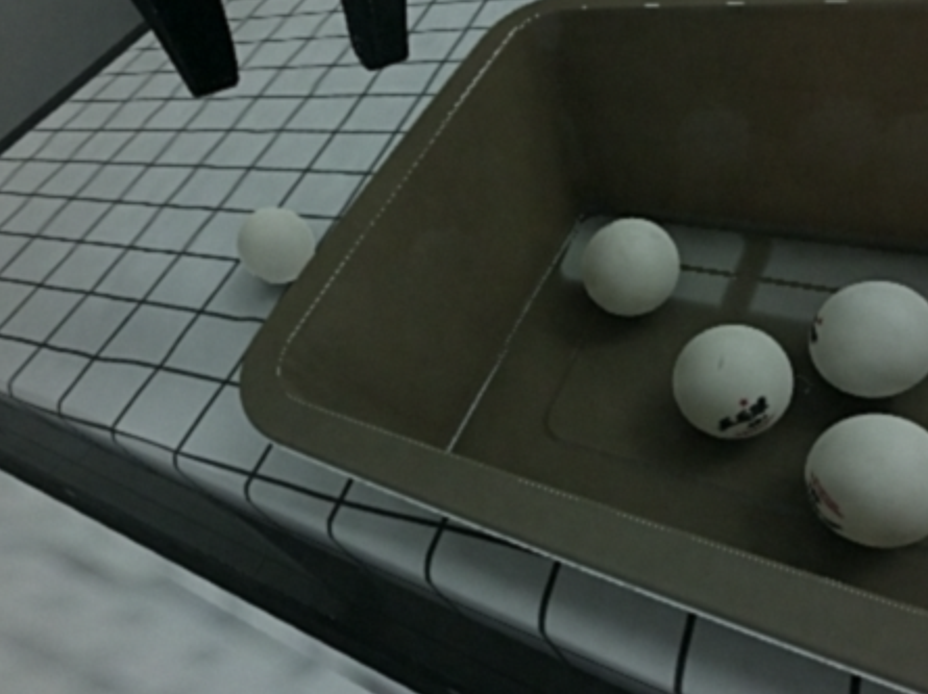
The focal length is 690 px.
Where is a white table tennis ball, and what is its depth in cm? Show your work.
Position in the image: (707, 372)
Edge pixels: (673, 381), (792, 381)
Apparent size = 792 - 673 = 119 px
Physical size ~ 3.8 cm
Depth = focal length * physical size / apparent size = 690 * 3.8 / 119 = 22.0 cm
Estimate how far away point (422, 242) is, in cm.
25.9
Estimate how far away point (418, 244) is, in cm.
25.7
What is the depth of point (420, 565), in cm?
25.9
